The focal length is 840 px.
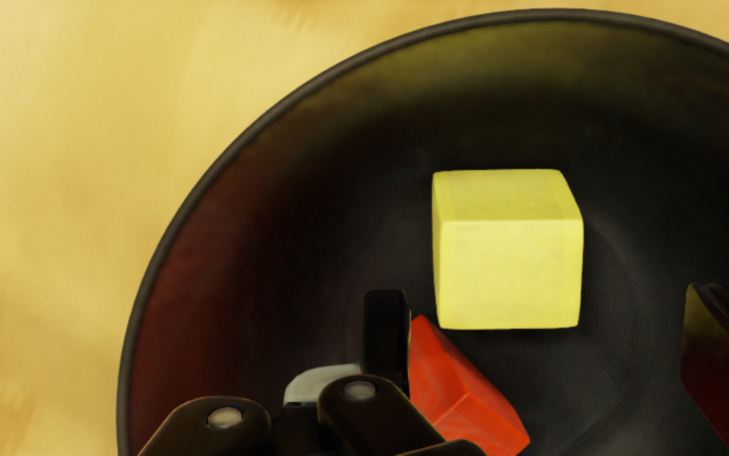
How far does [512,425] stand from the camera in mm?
209

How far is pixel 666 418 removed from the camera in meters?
0.23

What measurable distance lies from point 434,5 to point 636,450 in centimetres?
13.5

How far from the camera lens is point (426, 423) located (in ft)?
0.36

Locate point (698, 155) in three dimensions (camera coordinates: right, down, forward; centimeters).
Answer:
(8.1, -1.8, 20.4)

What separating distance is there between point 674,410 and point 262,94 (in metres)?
0.14

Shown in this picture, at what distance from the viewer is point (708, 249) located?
220 millimetres

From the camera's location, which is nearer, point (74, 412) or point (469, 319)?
point (469, 319)

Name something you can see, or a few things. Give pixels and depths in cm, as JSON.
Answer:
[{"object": "yellow block", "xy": [502, 252], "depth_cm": 19.8}]

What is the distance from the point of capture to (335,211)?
0.22 metres

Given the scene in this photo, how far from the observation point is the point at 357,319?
0.23 meters

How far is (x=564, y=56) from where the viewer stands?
0.18m

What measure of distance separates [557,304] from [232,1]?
0.11 m

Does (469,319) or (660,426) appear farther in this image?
(660,426)

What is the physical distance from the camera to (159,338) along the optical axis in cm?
18.2

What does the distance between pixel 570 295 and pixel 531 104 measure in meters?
0.05

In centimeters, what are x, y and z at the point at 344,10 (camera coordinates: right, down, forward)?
(-0.5, -5.6, 21.8)

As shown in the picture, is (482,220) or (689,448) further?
(689,448)
